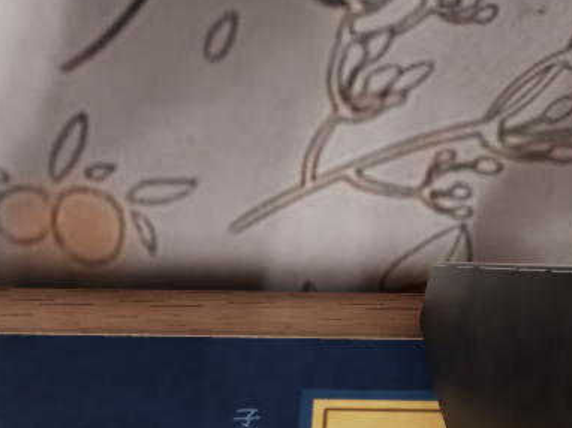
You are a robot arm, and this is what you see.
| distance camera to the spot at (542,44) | 11 cm |
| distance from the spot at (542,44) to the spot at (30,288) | 8 cm |
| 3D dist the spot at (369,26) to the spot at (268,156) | 2 cm |
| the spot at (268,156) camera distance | 12 cm |
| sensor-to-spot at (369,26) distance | 11 cm |
